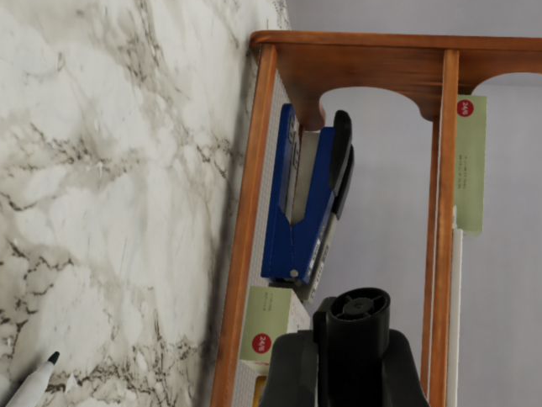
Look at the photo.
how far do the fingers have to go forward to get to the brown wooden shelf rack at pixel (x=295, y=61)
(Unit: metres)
0.443
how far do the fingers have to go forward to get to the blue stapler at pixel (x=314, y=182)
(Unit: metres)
0.426
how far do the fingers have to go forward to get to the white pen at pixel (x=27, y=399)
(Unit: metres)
0.087
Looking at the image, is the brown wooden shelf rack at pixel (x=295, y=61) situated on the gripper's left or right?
left
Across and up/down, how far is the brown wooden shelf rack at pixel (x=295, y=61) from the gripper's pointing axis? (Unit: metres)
0.027 left, then 0.029 down
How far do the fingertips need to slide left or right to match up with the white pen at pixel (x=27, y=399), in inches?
4.3 left
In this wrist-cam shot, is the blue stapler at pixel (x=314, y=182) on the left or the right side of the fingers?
left
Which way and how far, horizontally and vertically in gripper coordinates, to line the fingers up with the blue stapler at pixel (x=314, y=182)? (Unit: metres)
0.011 left, then 0.127 down
